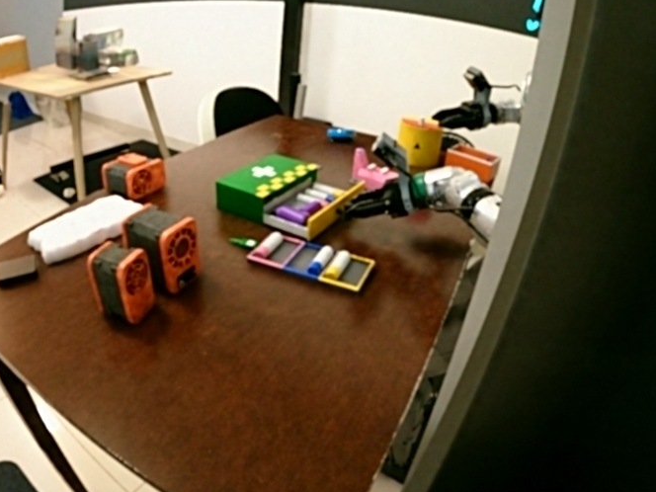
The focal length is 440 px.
**Question:** Now find how far the green box @ (264, 176) is from the tray @ (295, 257).
**Answer:** 207 millimeters

**Question:** From this vantage point, how far off is the green box @ (264, 176)?
**Answer:** 798 millimeters

**Question:** Measured from the camera, is the tray @ (295, 257) farther than the point at (242, 156)? (Y/N)
**Answer:** N

